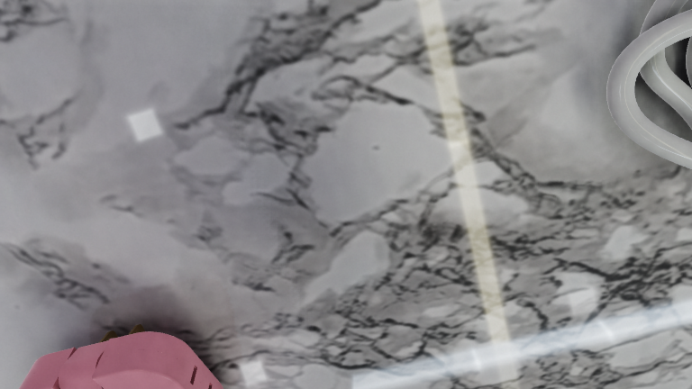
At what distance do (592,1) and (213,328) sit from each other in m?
0.185

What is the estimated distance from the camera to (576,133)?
0.490 ft

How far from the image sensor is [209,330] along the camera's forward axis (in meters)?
0.179

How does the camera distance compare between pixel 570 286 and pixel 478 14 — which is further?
pixel 570 286

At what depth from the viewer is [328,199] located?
0.160m

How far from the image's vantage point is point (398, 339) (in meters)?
0.175

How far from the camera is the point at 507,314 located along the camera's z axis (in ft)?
0.556

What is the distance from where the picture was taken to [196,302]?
175mm

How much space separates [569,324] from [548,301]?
0.014 meters

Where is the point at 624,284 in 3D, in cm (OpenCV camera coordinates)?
(10.7, 3.5, 16.4)

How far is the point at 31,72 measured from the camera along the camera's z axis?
0.153 metres

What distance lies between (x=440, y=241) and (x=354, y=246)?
0.108 ft

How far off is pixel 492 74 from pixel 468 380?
12.4 centimetres

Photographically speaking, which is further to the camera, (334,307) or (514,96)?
(334,307)

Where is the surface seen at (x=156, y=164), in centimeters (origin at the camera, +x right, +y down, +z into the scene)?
(-7.2, -1.1, 16.0)

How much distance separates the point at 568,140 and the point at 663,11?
46 millimetres

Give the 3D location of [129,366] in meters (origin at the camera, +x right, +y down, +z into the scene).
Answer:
(-0.074, 0.059, 0.145)

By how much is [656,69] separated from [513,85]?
1.61 inches

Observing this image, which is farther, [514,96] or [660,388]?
[660,388]

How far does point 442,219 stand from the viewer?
16.0cm

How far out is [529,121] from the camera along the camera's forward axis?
0.149 metres
